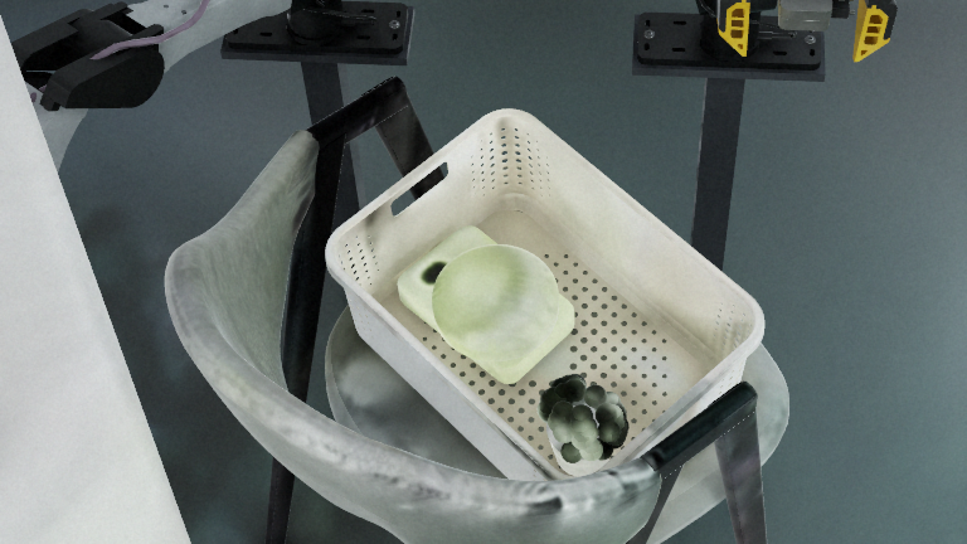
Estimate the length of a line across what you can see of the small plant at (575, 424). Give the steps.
True size ≈ 7.7 cm
Opposite edges: (548, 436), (624, 405)
Size in the image = √((624 − 548)² + (436 − 405)²) = 82 px
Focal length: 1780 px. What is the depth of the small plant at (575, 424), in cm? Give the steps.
Distance = focal length × true size ÷ size in the image = 1780 × 7.7 ÷ 82 = 167.1 cm
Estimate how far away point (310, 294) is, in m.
1.857
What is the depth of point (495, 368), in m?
1.731
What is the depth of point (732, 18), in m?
1.533
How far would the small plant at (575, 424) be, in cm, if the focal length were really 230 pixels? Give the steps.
Distance = focal length × true size ÷ size in the image = 230 × 7.7 ÷ 82 = 21.6 cm
